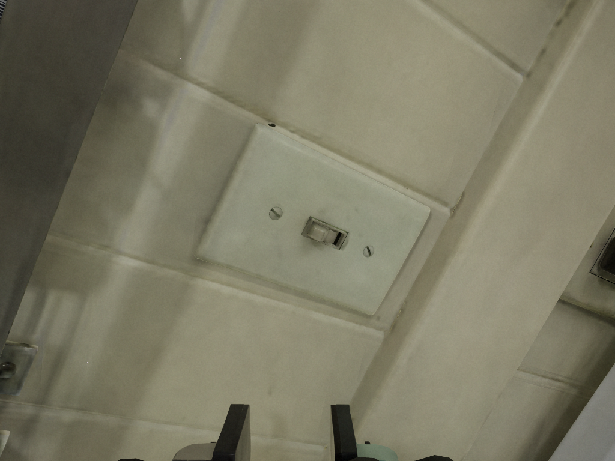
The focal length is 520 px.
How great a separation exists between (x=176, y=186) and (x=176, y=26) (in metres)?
0.068

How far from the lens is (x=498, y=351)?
0.332 meters

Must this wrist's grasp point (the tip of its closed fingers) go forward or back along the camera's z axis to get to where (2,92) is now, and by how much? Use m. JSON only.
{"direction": "back", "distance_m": 0.068}

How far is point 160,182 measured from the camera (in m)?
0.232

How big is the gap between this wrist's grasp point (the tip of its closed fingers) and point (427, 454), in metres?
0.186

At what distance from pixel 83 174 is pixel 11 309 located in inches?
3.55

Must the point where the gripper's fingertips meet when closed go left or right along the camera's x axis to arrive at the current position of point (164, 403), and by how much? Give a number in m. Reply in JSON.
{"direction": "left", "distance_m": 0.068}

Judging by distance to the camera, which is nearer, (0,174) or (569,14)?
(0,174)

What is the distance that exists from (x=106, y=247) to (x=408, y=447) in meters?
0.223

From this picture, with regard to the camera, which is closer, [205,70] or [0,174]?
[0,174]

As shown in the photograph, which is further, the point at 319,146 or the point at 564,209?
the point at 564,209

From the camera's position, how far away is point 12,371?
0.756 feet

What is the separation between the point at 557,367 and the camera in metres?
0.397

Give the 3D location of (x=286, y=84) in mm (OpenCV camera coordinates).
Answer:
(-10, -67, 239)

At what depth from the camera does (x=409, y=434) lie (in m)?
0.327

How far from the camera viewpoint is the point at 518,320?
33.0 centimetres

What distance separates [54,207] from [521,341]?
297 millimetres

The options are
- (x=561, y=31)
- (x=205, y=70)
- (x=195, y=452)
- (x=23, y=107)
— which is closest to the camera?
(x=23, y=107)

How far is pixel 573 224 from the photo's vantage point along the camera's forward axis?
319mm

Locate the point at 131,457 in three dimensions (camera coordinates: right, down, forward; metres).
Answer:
(-0.093, 0.120, 0.276)

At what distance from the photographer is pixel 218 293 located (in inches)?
10.32

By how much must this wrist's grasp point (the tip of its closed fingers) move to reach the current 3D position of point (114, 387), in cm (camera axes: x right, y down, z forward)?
(-8.9, 0.5, 6.6)

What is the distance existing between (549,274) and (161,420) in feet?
0.802

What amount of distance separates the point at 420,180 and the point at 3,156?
0.686 feet

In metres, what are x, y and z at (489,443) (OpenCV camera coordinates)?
(0.138, 0.161, 0.396)

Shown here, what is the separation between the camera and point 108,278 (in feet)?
0.780

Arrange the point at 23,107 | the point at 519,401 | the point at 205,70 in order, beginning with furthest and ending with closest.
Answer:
the point at 519,401 > the point at 205,70 > the point at 23,107
